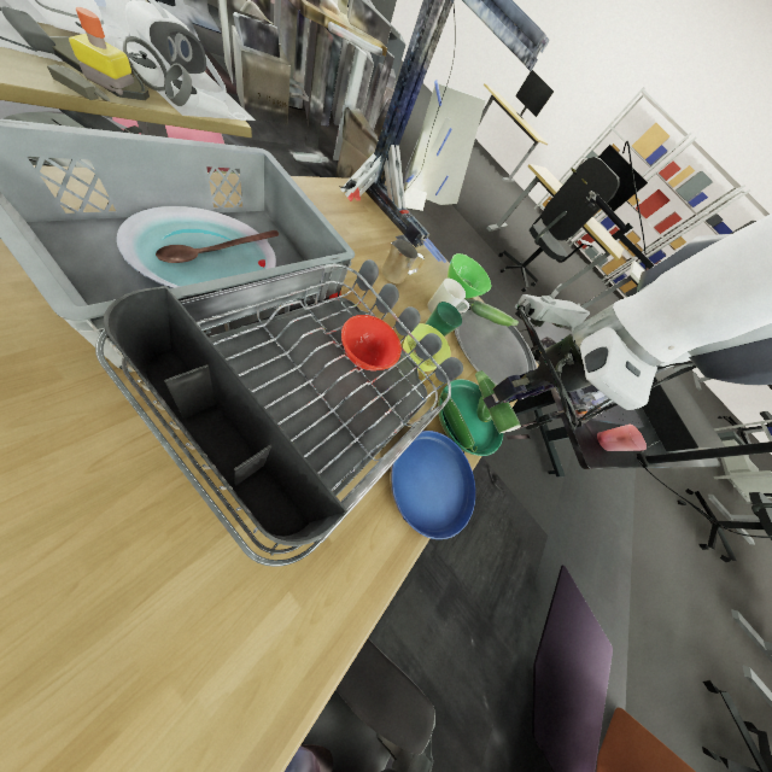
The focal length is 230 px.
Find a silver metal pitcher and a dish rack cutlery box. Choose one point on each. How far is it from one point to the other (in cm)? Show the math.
Silver metal pitcher: at (396, 273), depth: about 62.2 cm
Dish rack cutlery box: at (288, 495), depth: about 29.2 cm
Gap across the image: about 46.6 cm
Depth gap = 62.2 - 29.2 = 33.0 cm
Total distance = sqrt(gap across the image^2 + depth gap^2) = sqrt(46.6^2 + 33.0^2) = 57.1 cm
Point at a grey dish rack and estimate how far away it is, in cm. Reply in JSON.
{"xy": [273, 290], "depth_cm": 36.4}
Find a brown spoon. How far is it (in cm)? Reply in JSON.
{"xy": [181, 250], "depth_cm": 40.7}
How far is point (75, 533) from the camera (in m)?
0.247
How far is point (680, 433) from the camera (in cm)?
92.5
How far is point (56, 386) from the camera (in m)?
0.287
